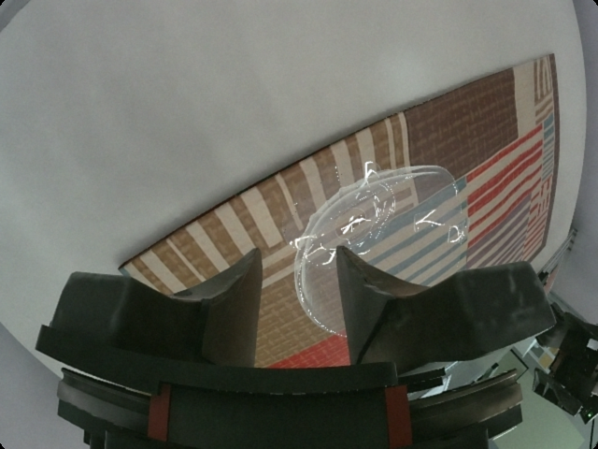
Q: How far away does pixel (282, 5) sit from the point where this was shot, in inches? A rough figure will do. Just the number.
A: 5
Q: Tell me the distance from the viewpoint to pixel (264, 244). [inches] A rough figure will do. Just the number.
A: 8
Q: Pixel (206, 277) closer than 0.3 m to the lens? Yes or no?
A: yes
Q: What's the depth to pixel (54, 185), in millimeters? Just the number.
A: 128
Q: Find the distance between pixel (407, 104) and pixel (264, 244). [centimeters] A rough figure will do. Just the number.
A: 16
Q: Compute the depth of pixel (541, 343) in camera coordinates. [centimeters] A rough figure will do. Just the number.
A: 35
